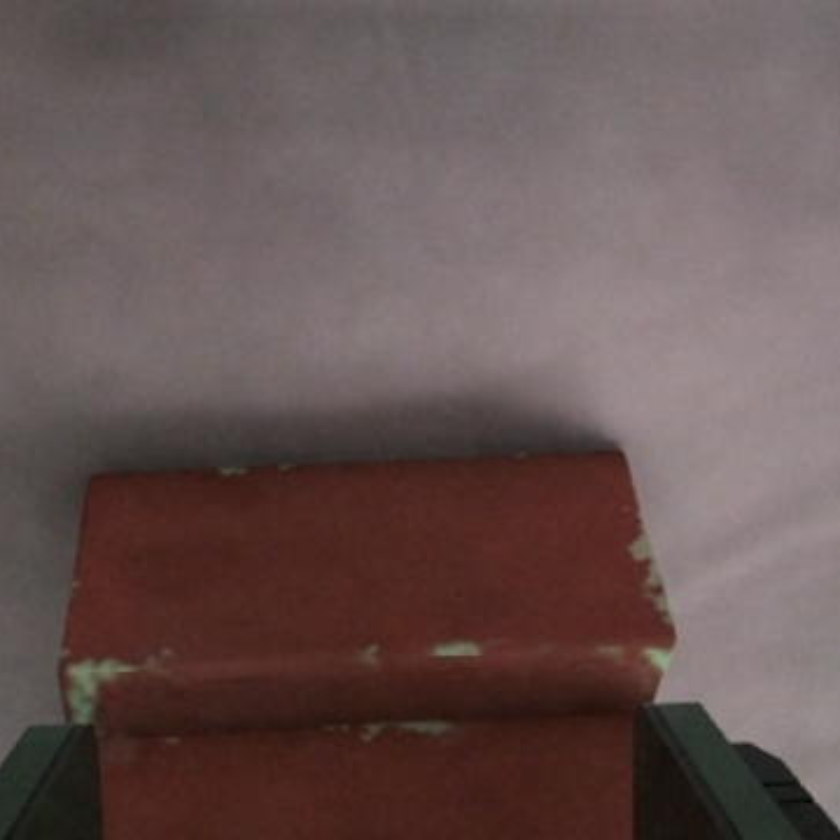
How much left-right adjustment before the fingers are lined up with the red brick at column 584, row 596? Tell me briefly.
Just about 41 mm to the right.
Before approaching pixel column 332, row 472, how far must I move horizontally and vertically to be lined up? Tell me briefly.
You'd go 7 mm to the left and 15 mm up.
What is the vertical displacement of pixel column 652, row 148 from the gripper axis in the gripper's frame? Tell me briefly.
Target offset 79 mm up.
